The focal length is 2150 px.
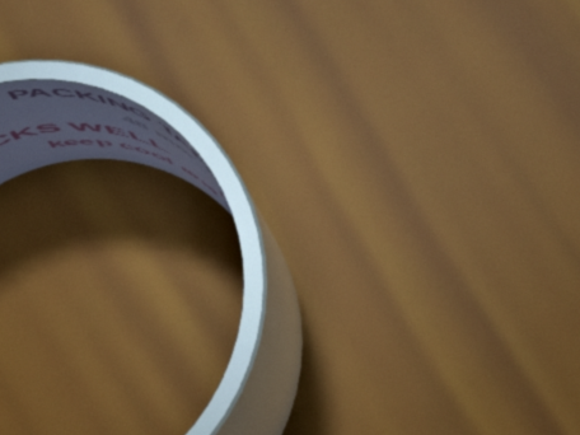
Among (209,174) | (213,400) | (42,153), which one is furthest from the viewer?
(42,153)

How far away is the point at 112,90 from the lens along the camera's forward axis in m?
0.37

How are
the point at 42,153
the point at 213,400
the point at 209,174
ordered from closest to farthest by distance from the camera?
1. the point at 213,400
2. the point at 209,174
3. the point at 42,153

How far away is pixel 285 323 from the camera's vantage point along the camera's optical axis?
0.38 meters

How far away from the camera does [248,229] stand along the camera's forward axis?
0.36m

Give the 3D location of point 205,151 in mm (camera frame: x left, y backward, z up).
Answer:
(15, -369, 11)

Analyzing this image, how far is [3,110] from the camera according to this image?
0.39 m

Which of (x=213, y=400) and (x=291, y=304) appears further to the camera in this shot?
(x=291, y=304)

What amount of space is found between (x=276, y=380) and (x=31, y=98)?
67 millimetres

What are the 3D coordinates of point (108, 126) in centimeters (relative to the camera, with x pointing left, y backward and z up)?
(3.4, -39.9, 1.7)

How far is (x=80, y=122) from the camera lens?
1.310 feet

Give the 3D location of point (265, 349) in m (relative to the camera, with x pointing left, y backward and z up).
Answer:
(0.004, -0.365, -0.022)

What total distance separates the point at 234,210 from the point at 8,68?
0.160 ft

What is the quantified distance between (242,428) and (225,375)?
0.051ft

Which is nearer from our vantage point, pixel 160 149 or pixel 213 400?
pixel 213 400

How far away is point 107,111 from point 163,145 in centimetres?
1.4

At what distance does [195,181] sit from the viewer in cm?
41.2

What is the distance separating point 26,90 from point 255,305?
2.35 inches

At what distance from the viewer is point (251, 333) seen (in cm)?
35.9

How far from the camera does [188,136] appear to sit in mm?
370

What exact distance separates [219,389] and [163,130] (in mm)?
52

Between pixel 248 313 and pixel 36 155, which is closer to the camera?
pixel 248 313

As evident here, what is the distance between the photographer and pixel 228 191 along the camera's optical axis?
0.37m
